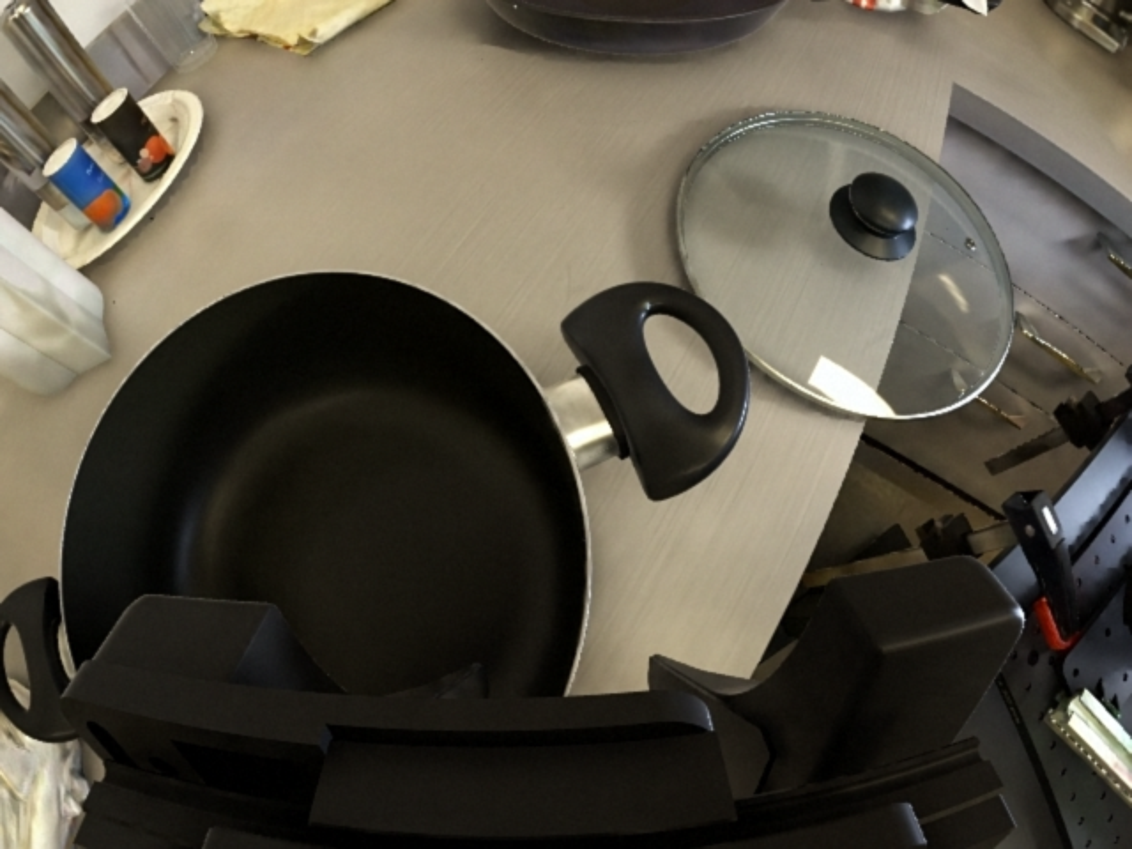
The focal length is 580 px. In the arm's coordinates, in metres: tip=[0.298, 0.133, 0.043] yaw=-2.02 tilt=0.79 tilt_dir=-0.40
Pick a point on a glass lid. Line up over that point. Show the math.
Glass lid: at (899, 276)
Going straight down, the gripper lands at: (580, 651)
Offset right in the picture ≈ 0.203 m
Offset up in the picture ≈ 0.184 m
Picture right, in the arm's axes = (cos(yaw), sin(yaw)) = (cos(-2.02), sin(-2.02)) = (-0.434, -0.901)
Picture up, in the arm's axes = (-sin(yaw), cos(yaw)) = (0.901, -0.434)
Move = offset right * picture right + offset up * picture up = 0.203 * (-0.434, -0.901) + 0.184 * (0.901, -0.434) = (0.078, -0.263) m
Target = tip + move = (0.298, 0.133) + (0.078, -0.263) = (0.376, -0.130) m
Length of the move = sqrt(0.078^2 + (-0.263)^2) = 0.274 m
Lined up already (within 0.02 m)? 0.274 >= 0.02, so no
